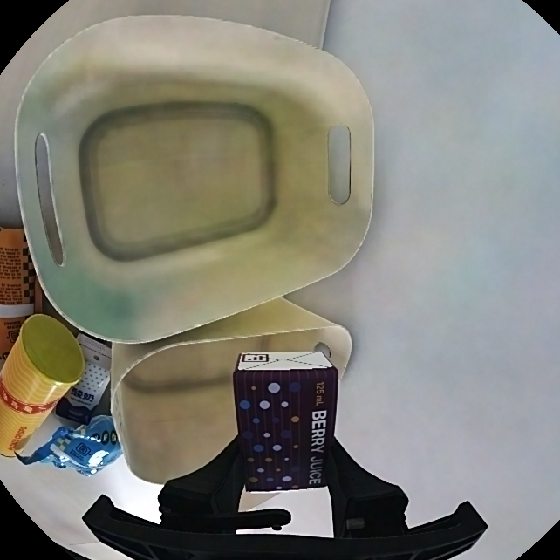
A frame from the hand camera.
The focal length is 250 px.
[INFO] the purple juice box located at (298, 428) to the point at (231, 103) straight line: 29.7 cm
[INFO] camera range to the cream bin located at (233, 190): 26.7 cm
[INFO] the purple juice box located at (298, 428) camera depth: 11.0 cm
